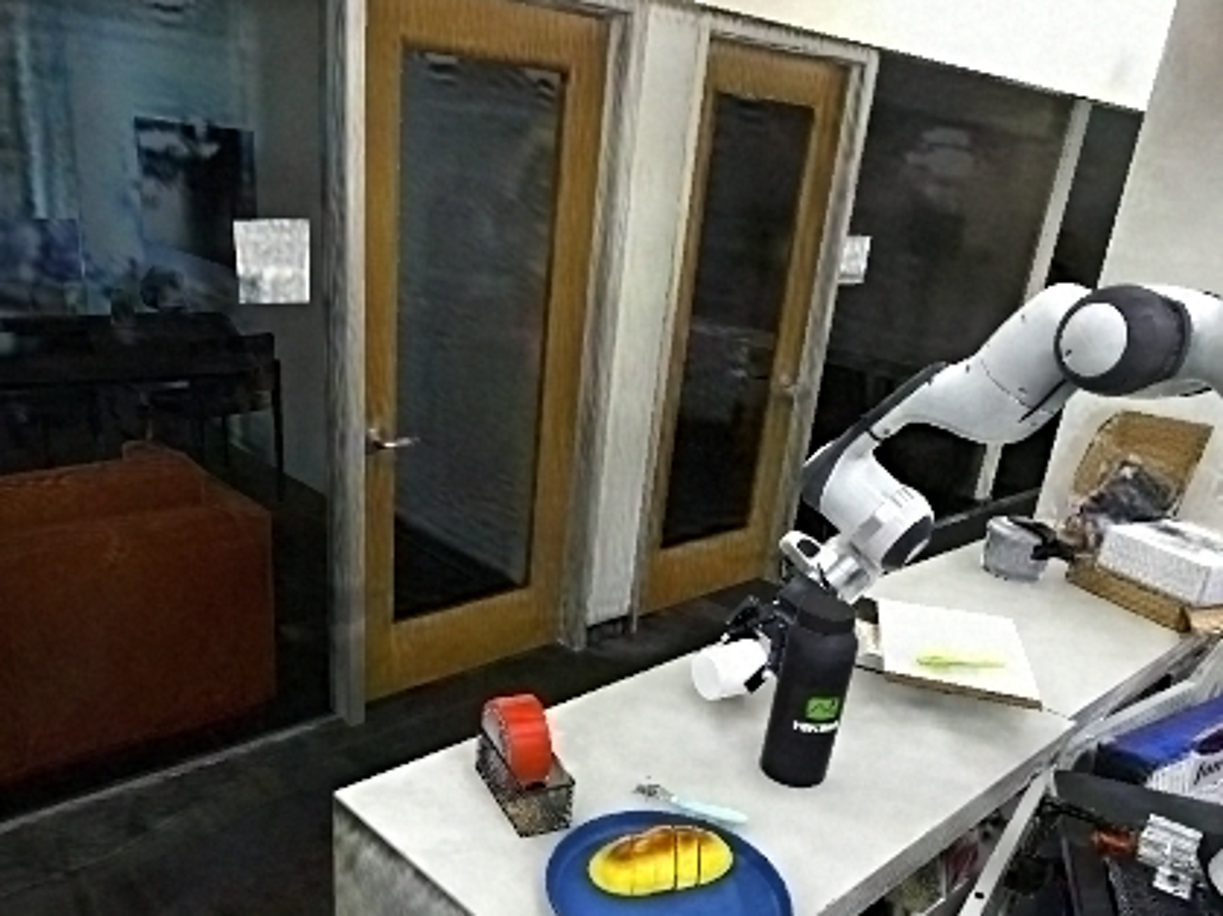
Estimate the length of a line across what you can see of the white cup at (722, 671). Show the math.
True size ≈ 10.2 cm
Edges: (695, 681), (767, 657)
Size in pixels = √((767 - 695)² + (681 - 657)²) = 76 px
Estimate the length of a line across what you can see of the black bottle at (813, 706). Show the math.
True size ≈ 8.2 cm
Edges: (773, 696), (843, 714)
Size in pixels = √((843 - 773)² + (714 - 696)²) = 72 px
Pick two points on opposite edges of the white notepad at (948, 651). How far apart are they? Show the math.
True size ≈ 21.9 cm
Edges: (881, 641), (1030, 665)
Size in pixels = √((1030 - 881)² + (665 - 641)²) = 151 px
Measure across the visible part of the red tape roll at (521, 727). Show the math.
True size ≈ 9.5 cm
Edges: (508, 697), (529, 781)
Size in pixels = √((529 - 508)² + (781 - 697)²) = 87 px
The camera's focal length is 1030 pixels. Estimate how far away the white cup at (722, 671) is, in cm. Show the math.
Depth = focal length × true size / size in pixels = 1030 × 10.2 / 76 = 138.2 cm
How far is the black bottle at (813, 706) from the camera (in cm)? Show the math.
Depth = focal length × true size / size in pixels = 1030 × 8.2 / 72 = 117.3 cm
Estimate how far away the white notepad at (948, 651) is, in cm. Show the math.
Depth = focal length × true size / size in pixels = 1030 × 21.9 / 151 = 149.4 cm
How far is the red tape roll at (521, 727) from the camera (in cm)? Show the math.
Depth = focal length × true size / size in pixels = 1030 × 9.5 / 87 = 112.5 cm
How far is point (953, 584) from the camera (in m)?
1.919
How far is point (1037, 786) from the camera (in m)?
1.418
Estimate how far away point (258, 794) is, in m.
2.890
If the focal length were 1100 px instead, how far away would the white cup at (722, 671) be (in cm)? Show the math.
Depth = focal length × true size / size in pixels = 1100 × 10.2 / 76 = 147.6 cm
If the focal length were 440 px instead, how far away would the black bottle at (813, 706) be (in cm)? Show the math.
Depth = focal length × true size / size in pixels = 440 × 8.2 / 72 = 50.1 cm
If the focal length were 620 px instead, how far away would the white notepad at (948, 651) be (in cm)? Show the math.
Depth = focal length × true size / size in pixels = 620 × 21.9 / 151 = 89.9 cm
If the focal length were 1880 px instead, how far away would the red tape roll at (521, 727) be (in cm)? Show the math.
Depth = focal length × true size / size in pixels = 1880 × 9.5 / 87 = 205.3 cm
